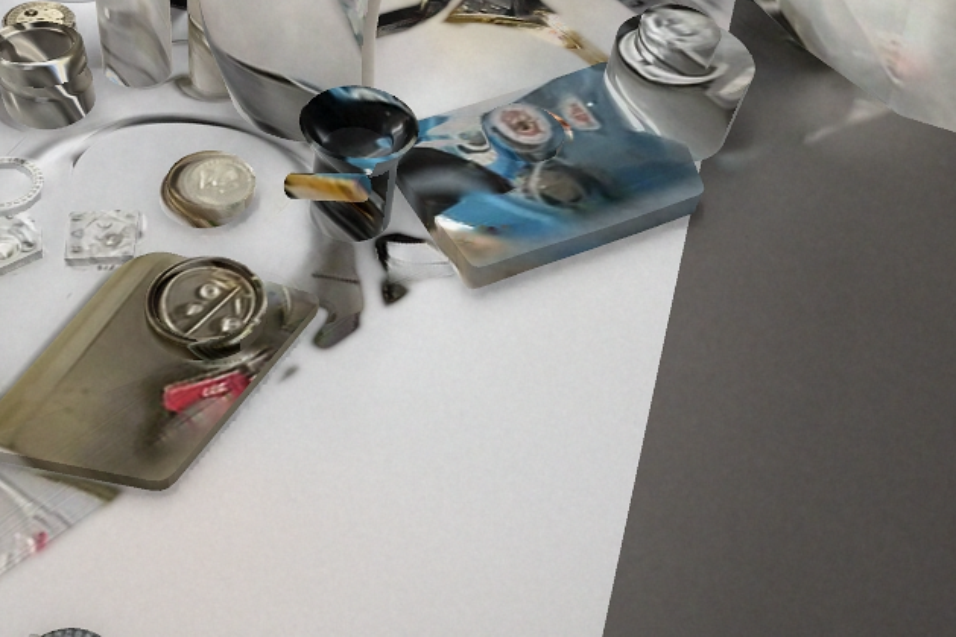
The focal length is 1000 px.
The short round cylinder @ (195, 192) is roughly 2.8 cm across.
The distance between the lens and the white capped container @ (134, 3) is 34.6 cm.
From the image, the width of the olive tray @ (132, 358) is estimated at 7.8 cm.
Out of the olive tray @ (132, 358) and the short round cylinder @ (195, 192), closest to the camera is the olive tray.
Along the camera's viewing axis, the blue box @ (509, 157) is 35.4 cm out.
